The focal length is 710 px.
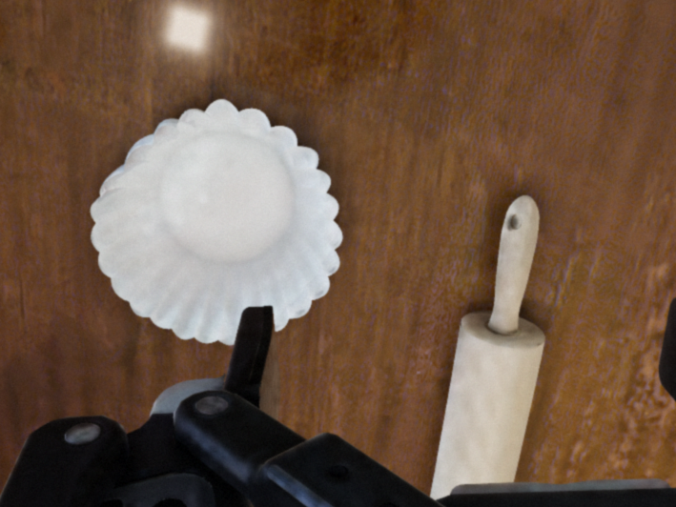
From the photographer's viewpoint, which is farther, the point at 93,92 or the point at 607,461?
the point at 607,461

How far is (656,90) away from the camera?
0.46 metres

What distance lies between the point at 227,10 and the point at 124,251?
0.535 feet

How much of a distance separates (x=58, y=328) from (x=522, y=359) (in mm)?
320

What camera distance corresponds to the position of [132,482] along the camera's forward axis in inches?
4.04

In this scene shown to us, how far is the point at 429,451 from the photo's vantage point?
549mm

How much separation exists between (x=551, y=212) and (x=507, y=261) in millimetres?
57

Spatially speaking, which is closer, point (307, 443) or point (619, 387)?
point (307, 443)

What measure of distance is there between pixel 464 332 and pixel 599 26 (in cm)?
21.2

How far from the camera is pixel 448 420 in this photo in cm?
49.8

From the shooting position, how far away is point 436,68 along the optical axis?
0.45 metres

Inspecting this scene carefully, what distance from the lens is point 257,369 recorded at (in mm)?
124

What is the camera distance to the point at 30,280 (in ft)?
1.60

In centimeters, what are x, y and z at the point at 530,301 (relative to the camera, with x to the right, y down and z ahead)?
(13.8, 3.5, 50.8)

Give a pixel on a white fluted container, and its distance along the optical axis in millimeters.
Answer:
(174, 200), 472 millimeters

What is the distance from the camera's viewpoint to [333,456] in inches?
3.55

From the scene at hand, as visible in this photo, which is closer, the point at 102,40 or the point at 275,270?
the point at 102,40

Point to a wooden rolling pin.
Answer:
(498, 386)

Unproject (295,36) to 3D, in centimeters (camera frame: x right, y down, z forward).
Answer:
(-2.6, -13.4, 43.9)
